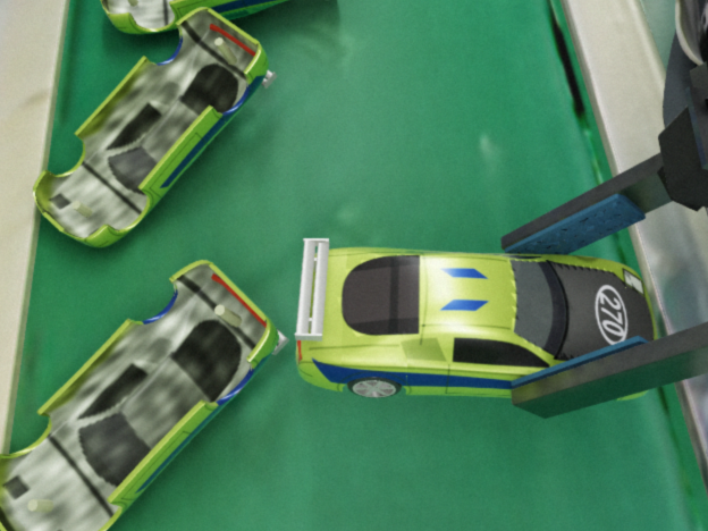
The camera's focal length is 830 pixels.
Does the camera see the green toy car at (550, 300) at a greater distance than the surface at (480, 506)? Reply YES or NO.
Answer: NO
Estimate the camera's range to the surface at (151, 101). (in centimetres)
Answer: 45.7 centimetres
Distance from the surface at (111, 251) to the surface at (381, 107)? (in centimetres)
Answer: 17.0 centimetres
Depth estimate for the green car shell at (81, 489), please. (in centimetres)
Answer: 36.0 centimetres
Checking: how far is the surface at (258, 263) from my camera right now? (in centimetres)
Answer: 42.2 centimetres
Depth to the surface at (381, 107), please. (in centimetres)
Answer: 47.5 centimetres
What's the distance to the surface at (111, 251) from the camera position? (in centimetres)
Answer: 42.8 centimetres
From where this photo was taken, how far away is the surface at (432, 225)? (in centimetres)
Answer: 43.3 centimetres
